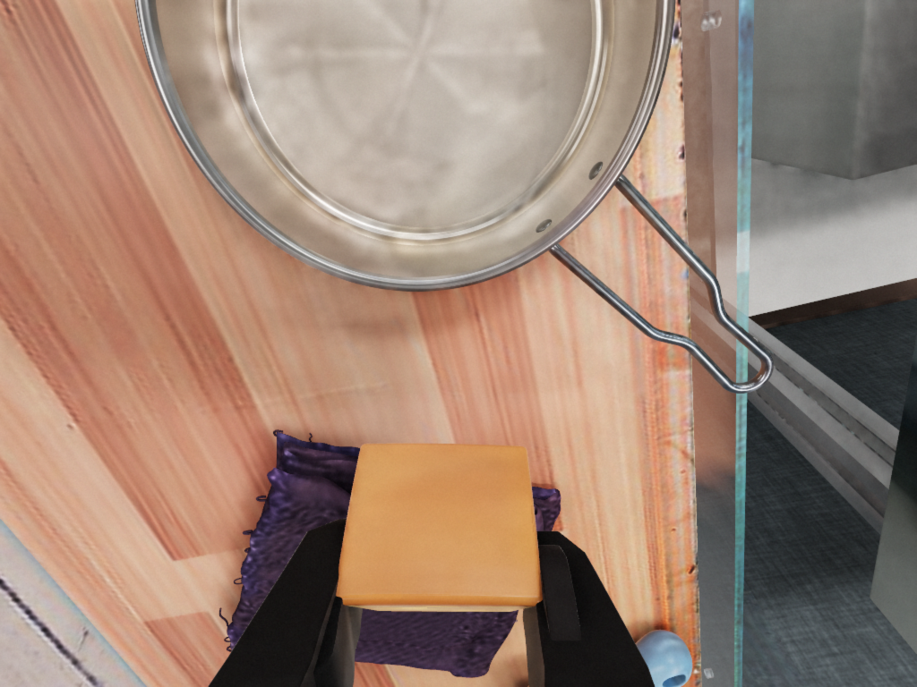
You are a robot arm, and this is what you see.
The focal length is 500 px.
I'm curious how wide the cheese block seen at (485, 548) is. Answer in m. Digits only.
0.038
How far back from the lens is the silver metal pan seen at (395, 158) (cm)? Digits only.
12.9
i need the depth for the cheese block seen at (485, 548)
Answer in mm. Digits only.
96
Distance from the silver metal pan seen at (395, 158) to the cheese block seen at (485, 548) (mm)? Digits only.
96
